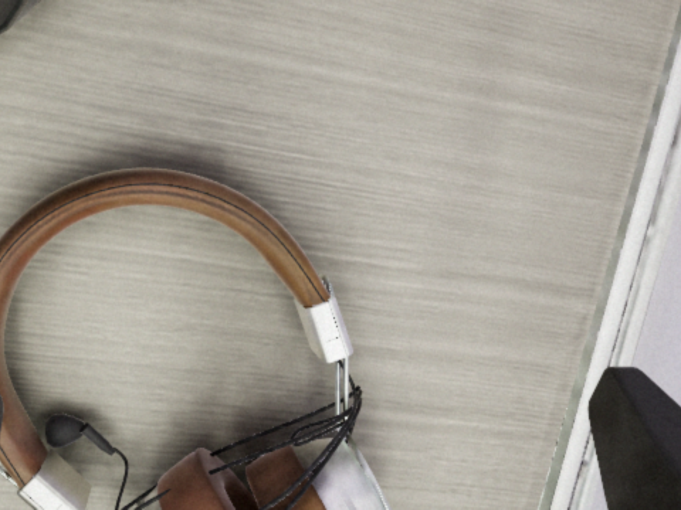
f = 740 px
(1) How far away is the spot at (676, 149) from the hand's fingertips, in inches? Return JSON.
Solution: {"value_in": 15.0}
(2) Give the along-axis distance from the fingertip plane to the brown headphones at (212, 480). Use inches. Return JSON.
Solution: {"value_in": 3.7}
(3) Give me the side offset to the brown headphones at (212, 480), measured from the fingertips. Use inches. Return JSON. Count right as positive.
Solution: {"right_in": -1.0}
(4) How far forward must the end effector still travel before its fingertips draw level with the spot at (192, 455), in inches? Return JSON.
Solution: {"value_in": 4.4}
